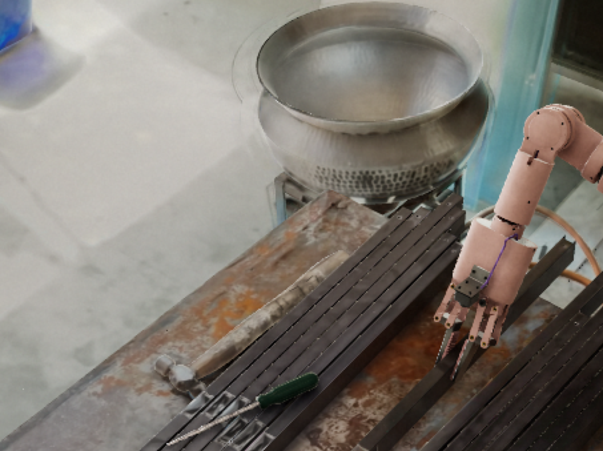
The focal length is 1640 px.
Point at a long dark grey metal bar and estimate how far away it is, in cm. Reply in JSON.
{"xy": [388, 437], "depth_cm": 200.4}
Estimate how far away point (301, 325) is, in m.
2.152
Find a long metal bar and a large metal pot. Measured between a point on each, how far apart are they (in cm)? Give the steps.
Long metal bar: pixel (352, 334), depth: about 214.3 cm
Large metal pot: pixel (381, 77), depth: about 336.8 cm
Difference in the image plane: about 41.6 cm
Depth difference = 336.8 - 214.3 = 122.5 cm
Total distance = sqrt(difference in the image plane^2 + depth difference^2) = sqrt(41.6^2 + 122.5^2) = 129.4 cm
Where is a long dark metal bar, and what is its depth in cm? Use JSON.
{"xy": [589, 296], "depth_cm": 221.4}
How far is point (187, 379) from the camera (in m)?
2.090
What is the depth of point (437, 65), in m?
3.323
